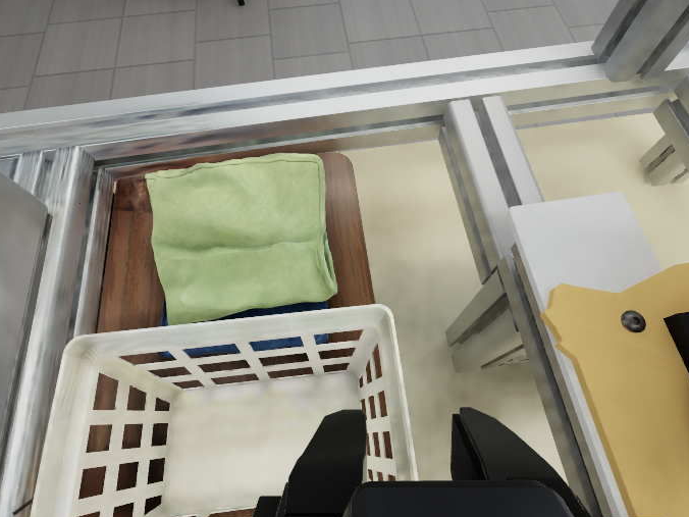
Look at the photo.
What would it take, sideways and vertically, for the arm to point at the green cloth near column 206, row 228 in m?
Left 0.110 m; up 0.048 m
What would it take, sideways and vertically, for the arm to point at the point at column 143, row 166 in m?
Left 0.169 m; up 0.086 m
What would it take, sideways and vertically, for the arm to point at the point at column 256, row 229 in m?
Left 0.080 m; up 0.047 m
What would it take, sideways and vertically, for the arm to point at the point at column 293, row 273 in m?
Left 0.056 m; up 0.023 m
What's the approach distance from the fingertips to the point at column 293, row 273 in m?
0.112 m
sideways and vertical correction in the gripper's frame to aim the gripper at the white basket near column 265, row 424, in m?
Left 0.067 m; down 0.054 m
